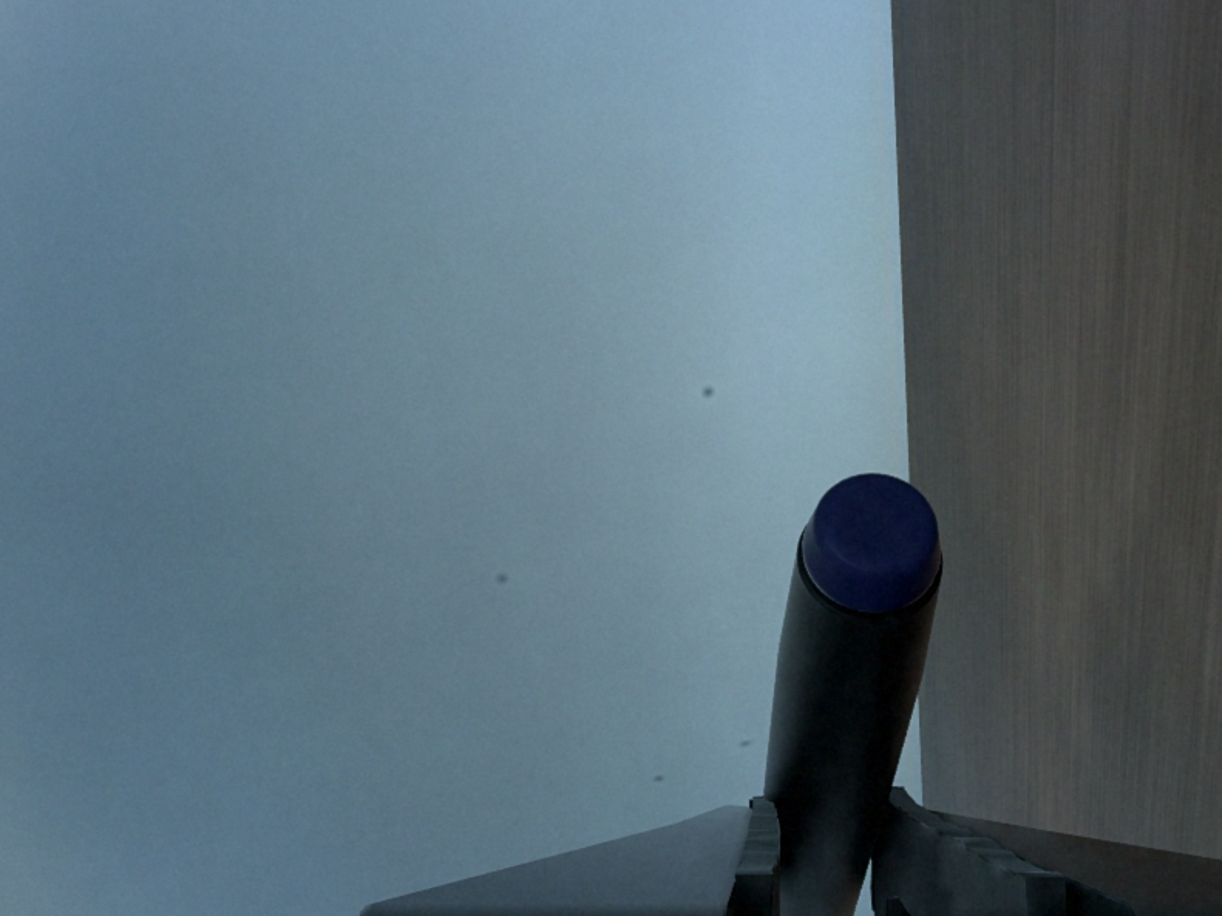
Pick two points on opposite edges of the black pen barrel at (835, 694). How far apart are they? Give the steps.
True size: about 1.2 cm
Opposite edges: (774, 683), (912, 709)
Size in the image = sqrt((912 - 774)^2 + (709 - 683)^2) = 140 px
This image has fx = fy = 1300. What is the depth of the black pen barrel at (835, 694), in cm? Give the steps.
Depth = focal length * true size / size in the image = 1300 * 1.2 / 140 = 11.1 cm
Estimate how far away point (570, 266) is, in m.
0.477
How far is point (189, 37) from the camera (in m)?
0.420
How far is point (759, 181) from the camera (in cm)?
47.6
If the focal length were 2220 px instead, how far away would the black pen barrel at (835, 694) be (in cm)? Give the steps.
Depth = focal length * true size / size in the image = 2220 * 1.2 / 140 = 19.0 cm
